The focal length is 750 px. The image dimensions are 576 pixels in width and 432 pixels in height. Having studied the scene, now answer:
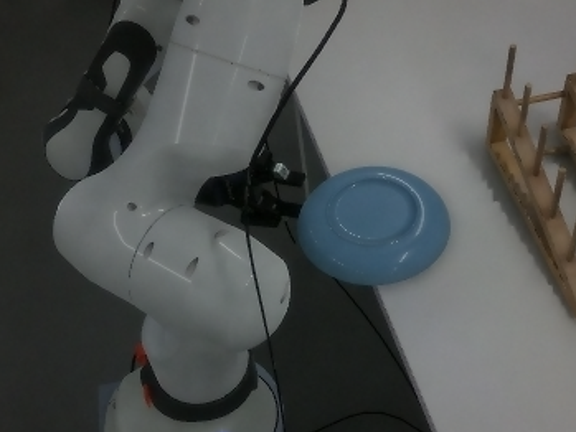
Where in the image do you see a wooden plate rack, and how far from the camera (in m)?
(540, 203), 0.920 m

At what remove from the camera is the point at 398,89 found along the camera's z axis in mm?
1169

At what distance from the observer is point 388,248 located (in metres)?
0.93

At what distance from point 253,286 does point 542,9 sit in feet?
2.83

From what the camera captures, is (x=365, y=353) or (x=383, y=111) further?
(x=365, y=353)

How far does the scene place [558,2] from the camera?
4.159 ft

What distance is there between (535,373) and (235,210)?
1.32m

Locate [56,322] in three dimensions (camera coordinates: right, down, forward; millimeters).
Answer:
(-590, 272, 1883)

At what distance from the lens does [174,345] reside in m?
0.71

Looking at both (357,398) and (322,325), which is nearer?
(357,398)

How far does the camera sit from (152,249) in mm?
661

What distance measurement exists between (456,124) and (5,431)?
124.4 centimetres

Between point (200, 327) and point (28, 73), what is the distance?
2.21 m

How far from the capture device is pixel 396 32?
1265 millimetres

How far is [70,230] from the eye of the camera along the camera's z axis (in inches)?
27.71

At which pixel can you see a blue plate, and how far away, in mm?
[385, 238], 942 mm

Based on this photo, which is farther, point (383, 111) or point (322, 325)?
point (322, 325)

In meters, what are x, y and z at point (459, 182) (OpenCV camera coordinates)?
(0.231, -0.045, 1.030)

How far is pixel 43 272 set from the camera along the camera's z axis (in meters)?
2.00
